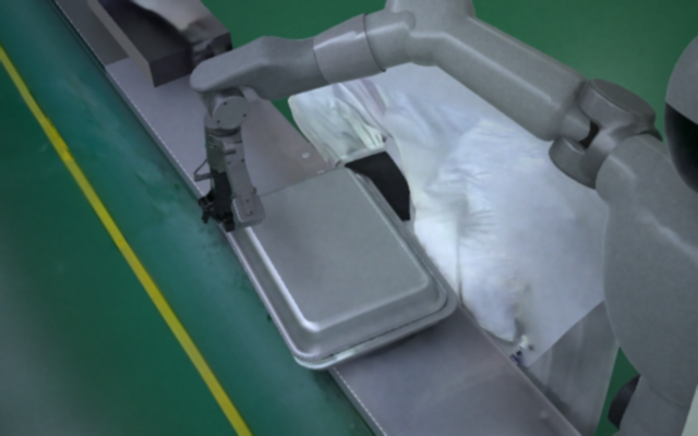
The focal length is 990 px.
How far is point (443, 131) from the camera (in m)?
1.816
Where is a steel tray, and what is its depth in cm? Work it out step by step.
Pixel: (334, 219)
Endpoints: (262, 301), (398, 226)
Size in the image = sqrt((398 - 262)^2 + (301 - 226)^2) = 155 px
True size: about 25.0 cm
Depth = focal length * true size / size in the image = 990 * 25.0 / 155 = 159.7 cm
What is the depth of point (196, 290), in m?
1.701
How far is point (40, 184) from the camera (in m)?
1.916
